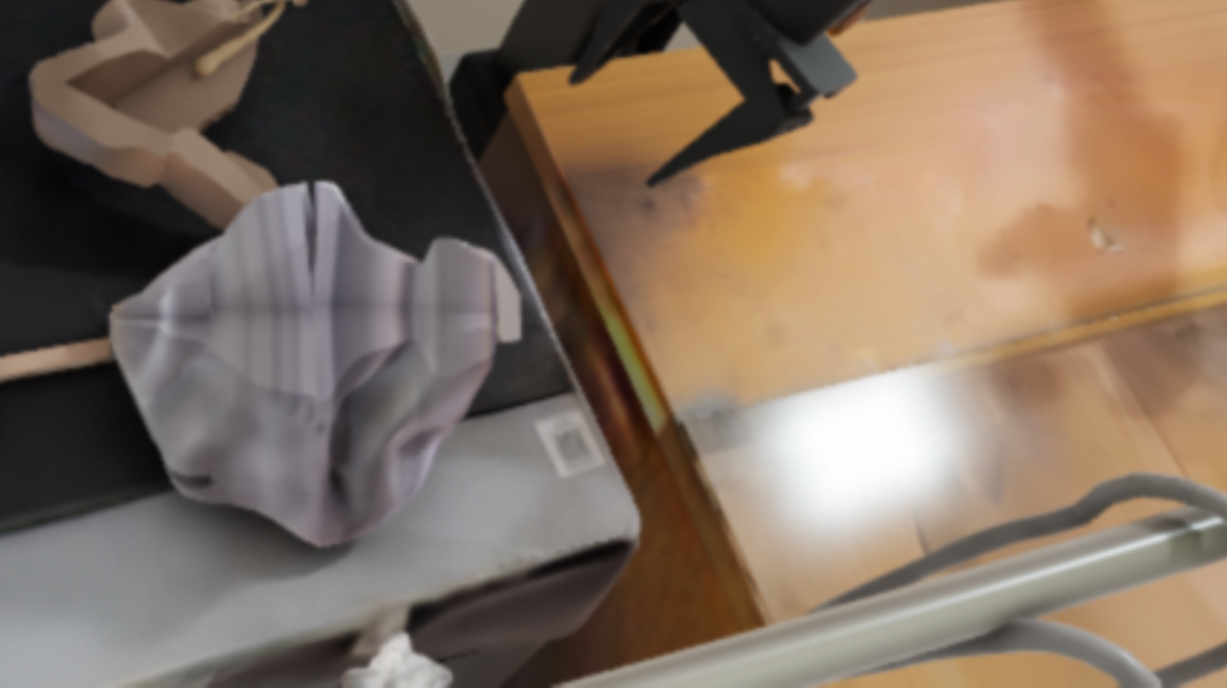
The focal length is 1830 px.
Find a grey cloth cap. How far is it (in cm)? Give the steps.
Location: (309, 378)
Edge pixels: (175, 263), (440, 443)
Apparent size = √((440 - 175)² + (443 - 263)²) = 320 px
Actual size ≈ 16.3 cm
Depth = focal length × actual size / apparent size = 1830 × 16.3 / 320 = 93.2 cm
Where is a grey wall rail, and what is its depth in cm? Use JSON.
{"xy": [1150, 542], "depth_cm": 48.1}
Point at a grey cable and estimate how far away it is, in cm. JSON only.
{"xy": [1064, 519], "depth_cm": 50.7}
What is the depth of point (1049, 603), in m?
0.468
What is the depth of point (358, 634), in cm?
93.7
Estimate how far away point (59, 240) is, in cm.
101.6
